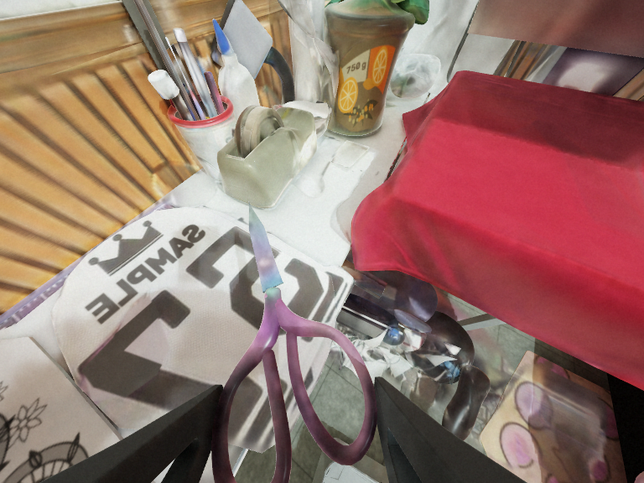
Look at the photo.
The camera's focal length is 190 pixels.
Need to know how much deeper the pen at (160, 46) is than pixel (543, 266).

1.3 inches

Need to know how much deeper the purple cutting mat at (35, 301) is than the purple scissors at (288, 323).

5.1 inches

Please report the distance between the lens and pixel (18, 427).

6.0 inches

Where along the depth axis is the green tape dispenser at (291, 146), counting from the camera?

11.4 inches

How much farther from the camera is pixel (366, 73) than pixel (244, 33)?

1.9 inches

